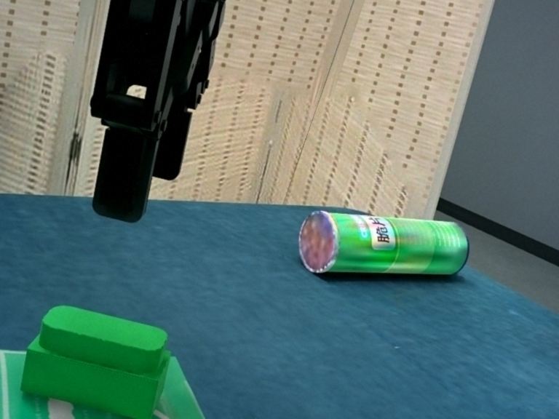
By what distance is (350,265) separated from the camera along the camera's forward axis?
88.1 centimetres

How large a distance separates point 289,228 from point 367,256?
0.176 meters

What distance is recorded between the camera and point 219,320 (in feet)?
2.311

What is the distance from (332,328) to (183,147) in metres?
0.378

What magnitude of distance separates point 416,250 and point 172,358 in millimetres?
525

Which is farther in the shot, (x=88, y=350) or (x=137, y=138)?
(x=88, y=350)

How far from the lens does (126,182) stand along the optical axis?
0.325 m

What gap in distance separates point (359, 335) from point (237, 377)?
0.573 feet

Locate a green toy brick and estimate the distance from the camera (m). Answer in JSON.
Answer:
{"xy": [90, 377], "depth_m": 0.370}

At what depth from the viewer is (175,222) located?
948mm

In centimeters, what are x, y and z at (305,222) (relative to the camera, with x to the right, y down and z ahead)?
(3.0, 1.5, 90.3)

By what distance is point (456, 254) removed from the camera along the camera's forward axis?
958 millimetres

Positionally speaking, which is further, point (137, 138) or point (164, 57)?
point (137, 138)

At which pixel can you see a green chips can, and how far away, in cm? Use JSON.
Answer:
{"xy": [391, 242], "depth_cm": 90.0}

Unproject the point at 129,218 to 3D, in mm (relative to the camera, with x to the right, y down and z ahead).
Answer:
(-64, 4, 336)

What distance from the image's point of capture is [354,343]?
28.52 inches

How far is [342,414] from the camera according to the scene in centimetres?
59.1

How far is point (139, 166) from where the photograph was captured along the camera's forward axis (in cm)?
32.4

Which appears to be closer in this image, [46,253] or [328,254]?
[46,253]
